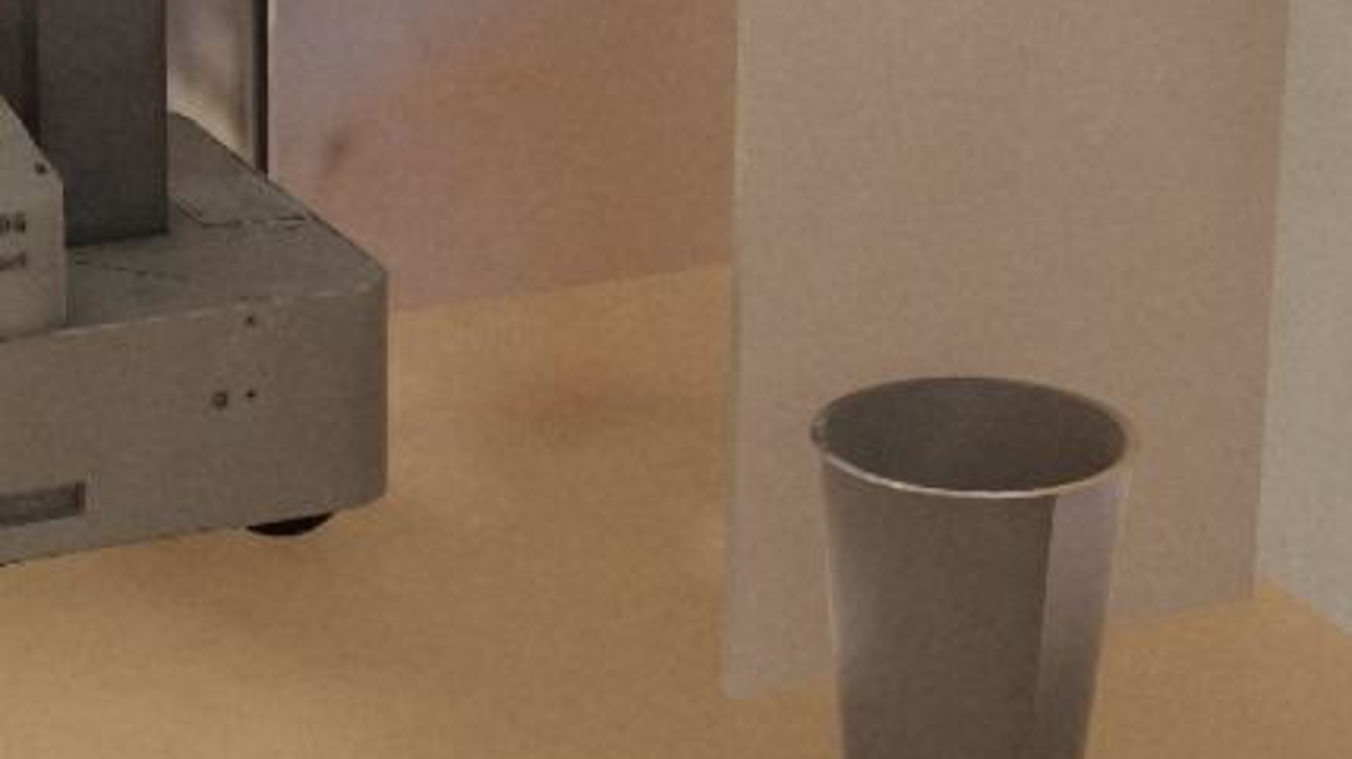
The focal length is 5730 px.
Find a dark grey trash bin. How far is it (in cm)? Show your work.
Pixel: (921, 473)
Edges: (829, 606), (1108, 606)
Span in the image = 1108 − 829 = 279 px
Physical span ≈ 20.5 cm
Distance from the camera = focal length × physical span ÷ span in the image = 5730 × 20.5 ÷ 279 = 421.0 cm
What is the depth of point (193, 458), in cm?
454.4
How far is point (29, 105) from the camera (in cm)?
458.8
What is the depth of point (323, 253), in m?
4.647
